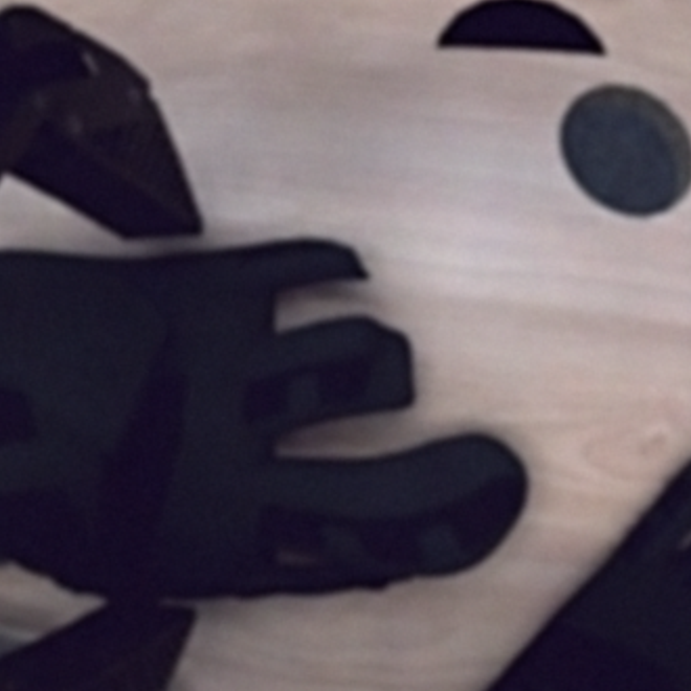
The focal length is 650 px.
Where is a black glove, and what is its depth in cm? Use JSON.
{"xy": [76, 361], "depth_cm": 17.2}
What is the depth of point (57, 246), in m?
0.192
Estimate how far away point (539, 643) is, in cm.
18.1
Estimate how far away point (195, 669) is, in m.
0.184
